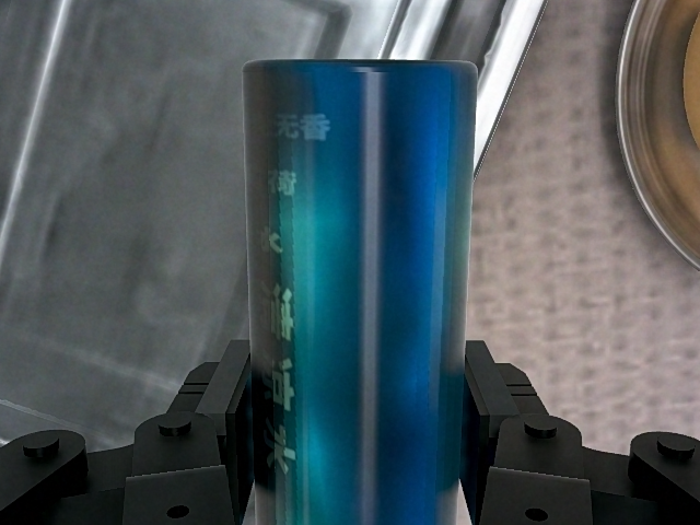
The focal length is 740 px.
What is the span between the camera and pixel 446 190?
0.380ft

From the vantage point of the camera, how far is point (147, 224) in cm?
23.9

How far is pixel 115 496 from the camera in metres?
0.106

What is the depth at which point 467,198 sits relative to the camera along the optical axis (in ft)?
0.400

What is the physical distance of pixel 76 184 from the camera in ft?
0.775

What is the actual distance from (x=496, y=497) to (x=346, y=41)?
0.554 feet

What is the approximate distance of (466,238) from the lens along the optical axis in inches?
4.89

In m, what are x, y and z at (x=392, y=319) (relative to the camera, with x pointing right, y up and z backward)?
(0.007, -0.009, -0.116)

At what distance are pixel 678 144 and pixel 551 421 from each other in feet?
0.496

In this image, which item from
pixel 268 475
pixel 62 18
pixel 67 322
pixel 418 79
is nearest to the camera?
pixel 418 79

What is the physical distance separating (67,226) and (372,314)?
15.8 centimetres

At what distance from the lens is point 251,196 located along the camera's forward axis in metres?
0.122

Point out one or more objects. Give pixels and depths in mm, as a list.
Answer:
- blue bottle (345, 397): 119 mm

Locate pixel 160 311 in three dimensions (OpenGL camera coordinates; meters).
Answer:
(-0.063, -0.016, -0.245)

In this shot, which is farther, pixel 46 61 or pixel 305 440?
pixel 46 61

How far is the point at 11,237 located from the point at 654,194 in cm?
20.5

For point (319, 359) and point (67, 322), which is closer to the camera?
point (319, 359)

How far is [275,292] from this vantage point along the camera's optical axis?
0.394ft
